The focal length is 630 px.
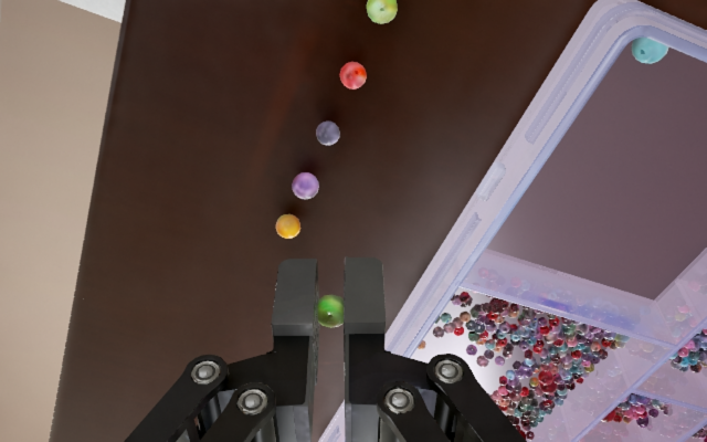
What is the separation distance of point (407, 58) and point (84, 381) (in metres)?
0.157

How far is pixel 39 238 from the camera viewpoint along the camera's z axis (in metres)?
1.194

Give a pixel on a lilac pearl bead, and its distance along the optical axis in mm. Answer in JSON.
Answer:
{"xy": [304, 181], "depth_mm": 155}

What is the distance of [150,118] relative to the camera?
0.151 metres

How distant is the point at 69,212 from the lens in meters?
1.154

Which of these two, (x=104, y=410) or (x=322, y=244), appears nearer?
(x=322, y=244)

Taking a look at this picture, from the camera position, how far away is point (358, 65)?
137 mm

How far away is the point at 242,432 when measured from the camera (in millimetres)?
98

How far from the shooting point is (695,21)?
13.5 centimetres

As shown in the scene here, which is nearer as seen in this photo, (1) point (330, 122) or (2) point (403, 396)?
(2) point (403, 396)

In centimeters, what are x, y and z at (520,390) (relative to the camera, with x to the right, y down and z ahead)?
(5.5, 5.6, 20.9)

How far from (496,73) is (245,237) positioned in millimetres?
79

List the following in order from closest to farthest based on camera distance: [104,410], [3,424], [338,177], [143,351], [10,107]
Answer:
[338,177], [143,351], [104,410], [10,107], [3,424]

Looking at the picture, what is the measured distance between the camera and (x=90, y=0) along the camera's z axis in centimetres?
63.3

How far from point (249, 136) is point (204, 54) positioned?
2.2cm

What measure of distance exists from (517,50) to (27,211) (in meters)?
1.196

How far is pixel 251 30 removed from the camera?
13.7cm

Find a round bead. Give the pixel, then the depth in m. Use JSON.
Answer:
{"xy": [349, 73], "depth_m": 0.137}

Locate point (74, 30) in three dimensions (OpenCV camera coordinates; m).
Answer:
(-0.414, -0.283, 0.937)
